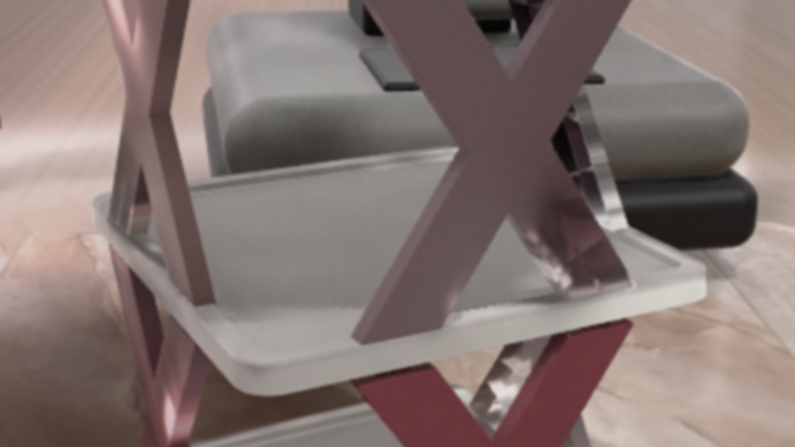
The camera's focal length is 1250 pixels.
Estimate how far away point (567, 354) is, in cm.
62.3
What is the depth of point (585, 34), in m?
0.57
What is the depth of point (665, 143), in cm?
110.4
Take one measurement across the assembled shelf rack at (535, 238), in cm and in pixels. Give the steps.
Actual span ≈ 30.6 cm
Edges: (98, 228), (635, 228)
Apparent span = 635 - 98 = 537 px
